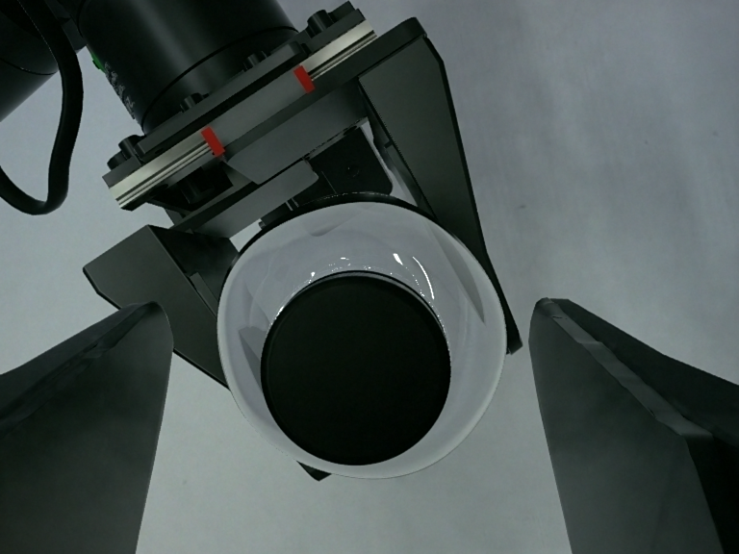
Identify whichever of point (1, 185) and point (565, 193) lies farther from the camera. Point (565, 193)
Identify whichever of point (195, 485) and point (653, 478) lies farther from the camera. Point (195, 485)
What's the spatial distance between point (678, 60) and point (536, 127)? 7.6 cm
Point (195, 485) from point (653, 478), distance? 45.2 cm
How much distance separates the camera from point (536, 127)? 45.2 cm
Quick one: depth of point (678, 60)? 42.4 cm
What is the distance between point (1, 185) and point (565, 193), measured point to point? 27.2 cm
Estimate depth: point (314, 534). 47.1 cm
